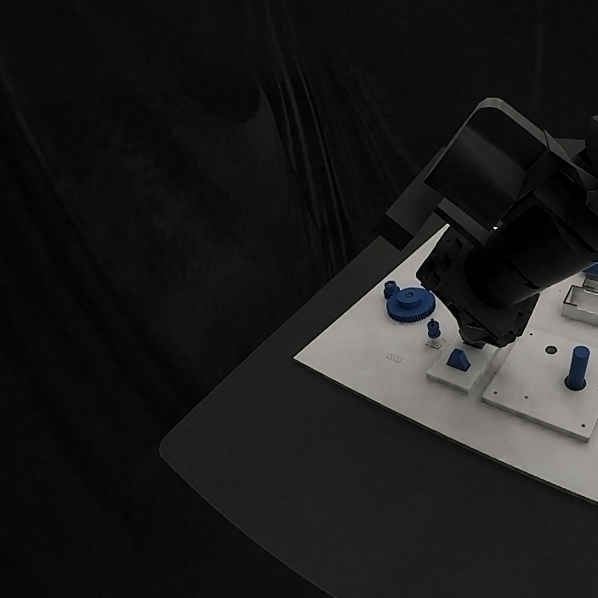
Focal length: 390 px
Quick check: width of the large blue gear at [395, 310]?
[A] 9.3 inches [B] 4.8 inches [C] 2.5 inches
C

How far off is the large blue gear at [395, 310] from whoever took this picture?
[A] 19.0 inches [B] 41.0 inches
A

